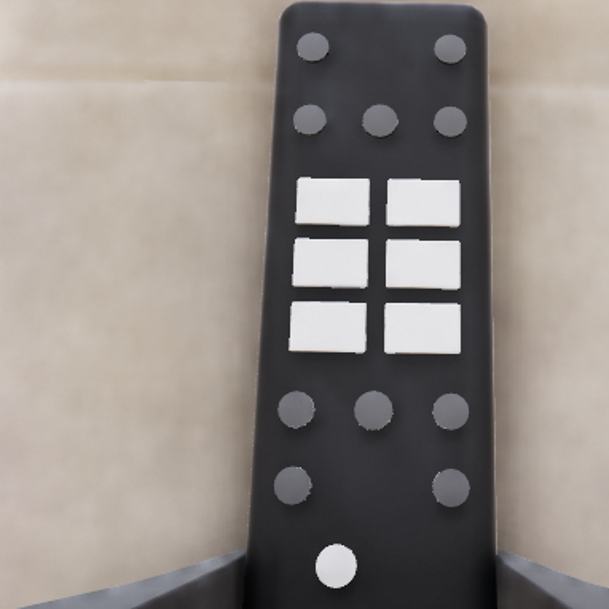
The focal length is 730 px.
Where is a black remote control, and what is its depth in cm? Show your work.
Pixel: (349, 485)
Opposite edges: (256, 369), (493, 369)
Size in the image = 493 - 256 = 237 px
True size ≈ 3.8 cm
Distance from the camera = focal length · true size / size in the image = 730 · 3.8 / 237 = 11.7 cm
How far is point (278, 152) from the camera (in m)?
0.12
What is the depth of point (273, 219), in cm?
12.2
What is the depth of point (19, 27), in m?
0.15
